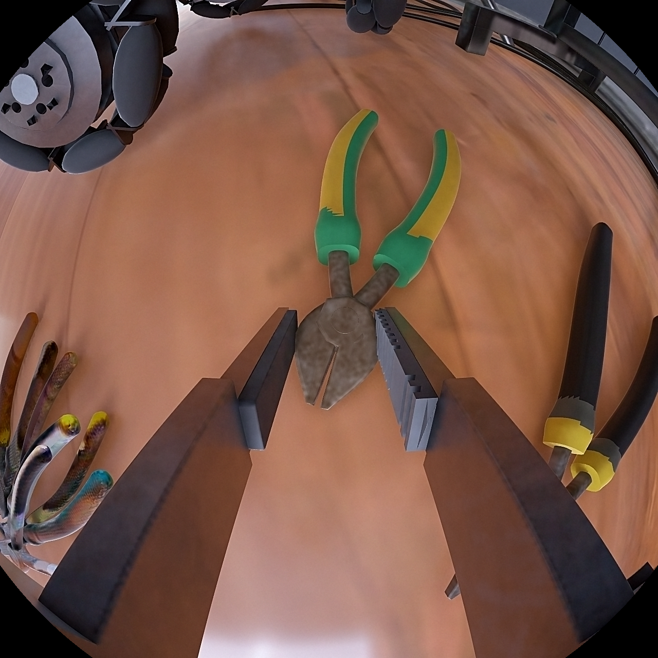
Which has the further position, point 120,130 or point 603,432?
point 120,130

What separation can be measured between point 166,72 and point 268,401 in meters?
0.181

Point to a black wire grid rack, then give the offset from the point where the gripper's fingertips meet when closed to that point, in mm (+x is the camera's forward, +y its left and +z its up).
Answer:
(471, 47), offset (81, -166, 333)

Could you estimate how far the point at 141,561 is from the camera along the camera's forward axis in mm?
14

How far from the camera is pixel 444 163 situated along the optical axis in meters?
0.107

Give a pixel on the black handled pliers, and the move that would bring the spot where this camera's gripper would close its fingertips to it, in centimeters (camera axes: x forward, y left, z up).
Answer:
[589, 347], offset (-1.3, -11.0, -0.9)

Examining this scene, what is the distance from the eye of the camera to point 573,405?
0.259 feet

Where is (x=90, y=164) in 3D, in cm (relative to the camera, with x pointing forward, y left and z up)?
(11.0, 15.4, 10.6)

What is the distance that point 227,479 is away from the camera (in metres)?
0.035

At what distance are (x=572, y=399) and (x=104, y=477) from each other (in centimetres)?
19.5

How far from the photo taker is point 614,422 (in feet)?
0.262

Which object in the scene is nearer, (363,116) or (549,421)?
(549,421)

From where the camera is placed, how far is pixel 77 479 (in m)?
0.083

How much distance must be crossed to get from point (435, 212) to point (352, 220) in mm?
34

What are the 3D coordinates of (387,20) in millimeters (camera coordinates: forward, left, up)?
(124, -48, 253)

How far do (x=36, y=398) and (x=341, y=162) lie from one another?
0.206 metres

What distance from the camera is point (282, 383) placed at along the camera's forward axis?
0.066m

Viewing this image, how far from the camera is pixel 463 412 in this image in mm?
33

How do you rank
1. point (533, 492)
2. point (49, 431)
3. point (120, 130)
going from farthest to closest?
1. point (120, 130)
2. point (49, 431)
3. point (533, 492)
